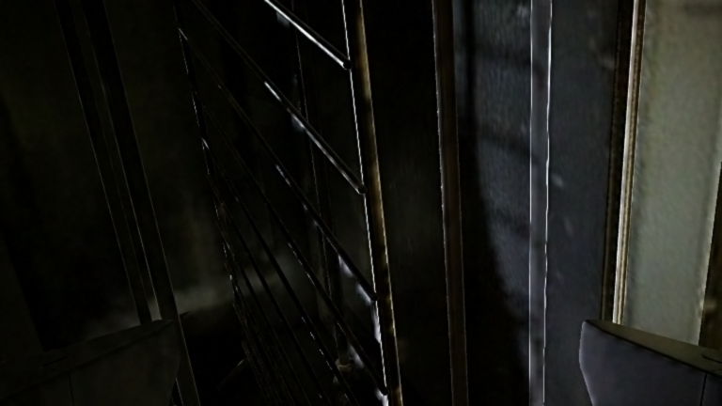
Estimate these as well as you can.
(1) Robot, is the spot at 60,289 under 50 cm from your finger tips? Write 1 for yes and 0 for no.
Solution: 1
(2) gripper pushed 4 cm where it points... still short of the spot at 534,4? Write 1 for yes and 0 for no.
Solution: 1
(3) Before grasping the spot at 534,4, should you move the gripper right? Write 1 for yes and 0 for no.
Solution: 1
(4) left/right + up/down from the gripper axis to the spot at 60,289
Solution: left: 16.9 cm, then down: 12.0 cm
